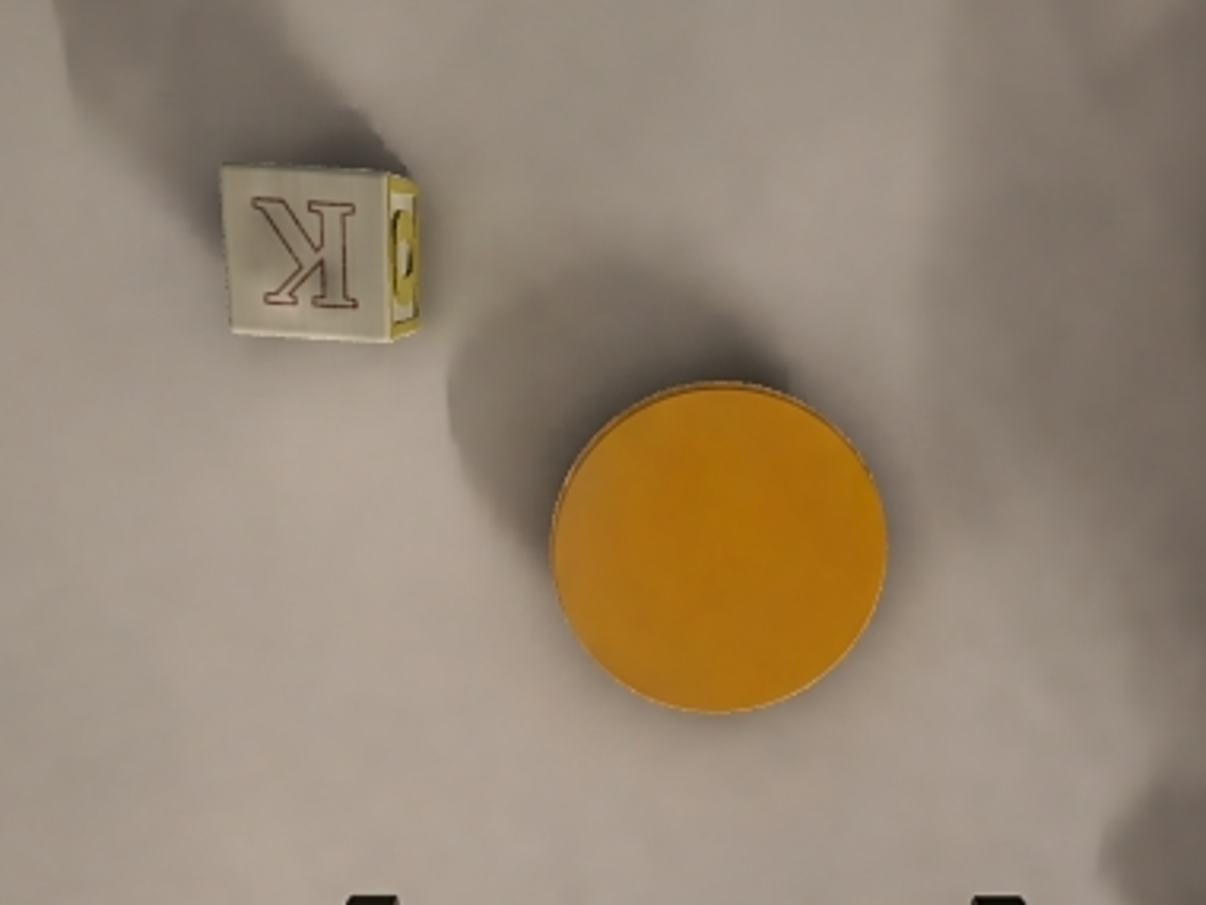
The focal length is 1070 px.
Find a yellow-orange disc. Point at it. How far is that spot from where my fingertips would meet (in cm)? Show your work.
Where the fingertips would meet: pixel (682, 901), depth ~ 17.4 cm
Yellow-orange disc: pixel (731, 554), depth ~ 22.6 cm
Forward = object depth - fingertip depth = 22.6 - 17.4 = 5.2 cm
Right of the fingertips ~ 1.2 cm
Down from the fingertips ~ -6.0 cm
Total distance = sqrt(forward**2 + right**2 + down**2) = sqrt(5.2**2 + 1.2**2 + (-6.0)**2) = 8.0 cm
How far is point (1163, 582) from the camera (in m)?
0.25
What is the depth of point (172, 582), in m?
0.25
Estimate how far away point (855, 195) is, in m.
0.22
